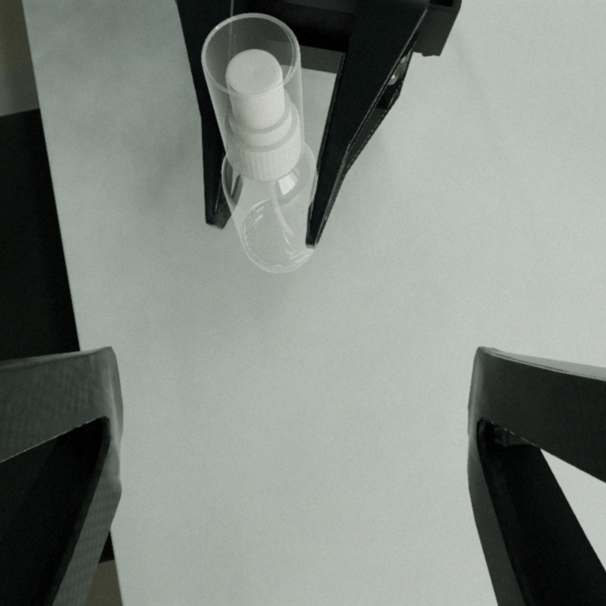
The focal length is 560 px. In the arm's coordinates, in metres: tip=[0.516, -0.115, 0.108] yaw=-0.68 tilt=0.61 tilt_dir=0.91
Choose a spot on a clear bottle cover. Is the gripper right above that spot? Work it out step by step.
Clear bottle cover: at (249, 129)
Spot straight below the gripper: (303, 426)
Error right in the image ≈ -0.012 m
Error up in the image ≈ 0.069 m
Image right, in the arm's axes = (cos(yaw), sin(yaw)) = (cos(-0.68), sin(-0.68)) = (0.778, -0.629)
Image up, in the arm's axes = (-sin(yaw), cos(yaw)) = (0.629, 0.778)
Move = error right × image right + error up × image up = -0.012 × (0.778, -0.629) + 0.069 × (0.629, 0.778) = (0.034, 0.061) m
Goal = tip + move = (0.516, -0.115) + (0.034, 0.061) = (0.550, -0.054) m
Length of the move = √(0.034² + 0.061²) = 0.070 m
Lined up (within 0.02 m)? 0.070 ≥ 0.02, so no
